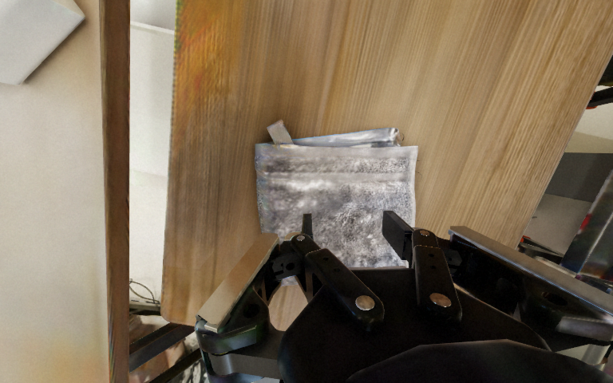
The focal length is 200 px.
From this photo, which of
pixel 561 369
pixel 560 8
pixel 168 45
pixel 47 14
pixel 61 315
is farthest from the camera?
pixel 168 45

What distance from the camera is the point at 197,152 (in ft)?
0.757

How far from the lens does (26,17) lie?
76mm

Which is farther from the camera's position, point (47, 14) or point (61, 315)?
point (61, 315)

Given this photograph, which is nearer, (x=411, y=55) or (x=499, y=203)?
(x=411, y=55)

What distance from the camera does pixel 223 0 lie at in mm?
196

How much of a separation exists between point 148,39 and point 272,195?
1.057 metres

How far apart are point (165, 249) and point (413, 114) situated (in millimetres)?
343

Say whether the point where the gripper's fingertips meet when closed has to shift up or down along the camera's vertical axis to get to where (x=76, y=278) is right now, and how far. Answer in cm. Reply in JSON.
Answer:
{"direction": "down", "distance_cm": 2.7}

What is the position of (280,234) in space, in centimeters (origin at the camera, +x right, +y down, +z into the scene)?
(-2.9, 4.9, 22.5)

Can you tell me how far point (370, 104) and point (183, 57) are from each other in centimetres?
20.3

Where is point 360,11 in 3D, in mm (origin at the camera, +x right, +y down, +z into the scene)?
(54, -179, 199)

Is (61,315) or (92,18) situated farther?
(61,315)

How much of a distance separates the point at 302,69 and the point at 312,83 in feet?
0.058

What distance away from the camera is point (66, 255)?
0.387ft

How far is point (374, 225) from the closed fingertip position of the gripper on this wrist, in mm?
71

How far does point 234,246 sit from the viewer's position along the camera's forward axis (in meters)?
0.258

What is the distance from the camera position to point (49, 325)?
13.0 centimetres

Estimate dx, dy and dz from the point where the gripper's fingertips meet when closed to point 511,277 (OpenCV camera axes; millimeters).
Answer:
(55, 12, -84)

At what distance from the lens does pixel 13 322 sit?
0.130m

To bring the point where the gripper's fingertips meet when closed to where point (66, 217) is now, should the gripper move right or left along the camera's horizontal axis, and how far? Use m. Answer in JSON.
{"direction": "left", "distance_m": 0.168}

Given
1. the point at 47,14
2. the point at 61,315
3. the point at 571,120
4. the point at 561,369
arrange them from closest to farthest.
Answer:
the point at 561,369 < the point at 47,14 < the point at 61,315 < the point at 571,120

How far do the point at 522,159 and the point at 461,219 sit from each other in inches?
3.70

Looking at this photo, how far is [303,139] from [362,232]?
12.5 centimetres

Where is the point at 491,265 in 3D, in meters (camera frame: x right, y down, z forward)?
(0.087, 0.035, 0.094)

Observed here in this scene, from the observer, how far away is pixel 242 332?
0.213 ft

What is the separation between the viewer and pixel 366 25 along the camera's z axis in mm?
202
